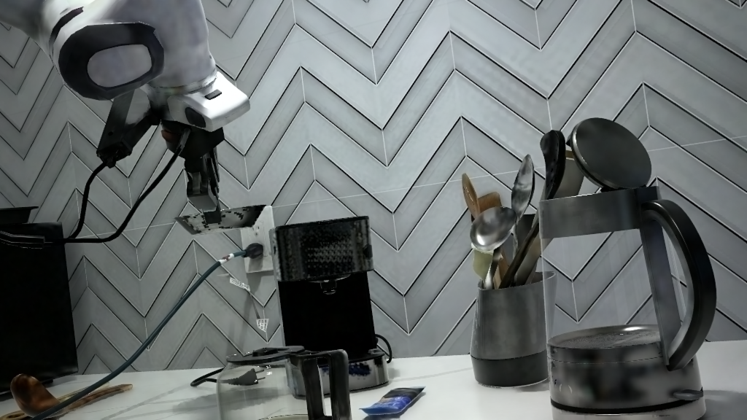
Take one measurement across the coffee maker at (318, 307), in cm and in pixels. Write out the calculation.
Physical size ≈ 14.4 cm
Endpoints: (278, 312), (370, 301)
Size in pixels = √((370 - 278)² + (312 - 301)²) = 93 px
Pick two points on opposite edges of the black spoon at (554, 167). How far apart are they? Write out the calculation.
Physical size ≈ 7.8 cm
Endpoints: (551, 129), (556, 193)
Size in pixels = √((556 - 551)² + (193 - 129)²) = 64 px
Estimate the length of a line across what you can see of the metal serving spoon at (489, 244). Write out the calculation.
Physical size ≈ 4.2 cm
Endpoints: (470, 238), (501, 249)
Size in pixels = √((501 - 470)² + (249 - 238)²) = 33 px
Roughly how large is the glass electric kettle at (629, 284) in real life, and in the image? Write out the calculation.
Physical size ≈ 29.7 cm
Endpoints: (619, 123), (637, 412)
Size in pixels = √((637 - 619)² + (412 - 123)²) = 290 px
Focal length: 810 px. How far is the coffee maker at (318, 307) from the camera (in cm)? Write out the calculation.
Distance from the camera = focal length · physical size / size in pixels = 810 · 14.4 / 93 = 125.4 cm
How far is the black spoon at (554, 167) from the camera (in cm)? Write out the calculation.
Distance from the camera = focal length · physical size / size in pixels = 810 · 7.8 / 64 = 98.7 cm
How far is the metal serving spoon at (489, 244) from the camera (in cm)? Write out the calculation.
Distance from the camera = focal length · physical size / size in pixels = 810 · 4.2 / 33 = 103.1 cm
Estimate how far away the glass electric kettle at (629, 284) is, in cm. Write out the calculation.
Distance from the camera = focal length · physical size / size in pixels = 810 · 29.7 / 290 = 83.0 cm
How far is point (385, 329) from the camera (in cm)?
145.1
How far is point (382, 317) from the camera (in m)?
1.45
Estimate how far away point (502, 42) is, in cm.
134.2
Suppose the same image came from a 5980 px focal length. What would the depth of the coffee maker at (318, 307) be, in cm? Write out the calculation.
Distance from the camera = focal length · physical size / size in pixels = 5980 · 14.4 / 93 = 925.9 cm
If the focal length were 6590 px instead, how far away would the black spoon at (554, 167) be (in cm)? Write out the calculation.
Distance from the camera = focal length · physical size / size in pixels = 6590 · 7.8 / 64 = 803.2 cm
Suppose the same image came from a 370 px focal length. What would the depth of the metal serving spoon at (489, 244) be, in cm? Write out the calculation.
Distance from the camera = focal length · physical size / size in pixels = 370 · 4.2 / 33 = 47.1 cm
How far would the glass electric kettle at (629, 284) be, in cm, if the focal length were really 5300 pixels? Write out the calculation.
Distance from the camera = focal length · physical size / size in pixels = 5300 · 29.7 / 290 = 542.8 cm
